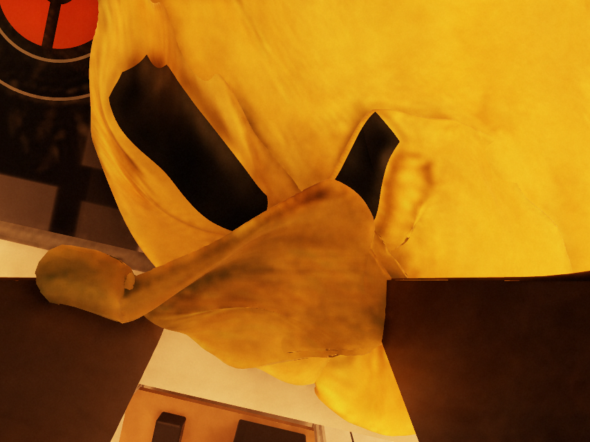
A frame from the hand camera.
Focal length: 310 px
**Question:** I want the one farther from the camera, pixel (408,357) or pixel (438,201).
**Answer:** pixel (438,201)

**Question:** What's the distance from my viewpoint to pixel (415,114)? [centimetres] Round it. Just the number.
**Answer:** 11

**Question:** Find the difference in distance from the camera, pixel (321,61) versus pixel (158,183). [centimetres] Round it. Just the number.
**Answer:** 2

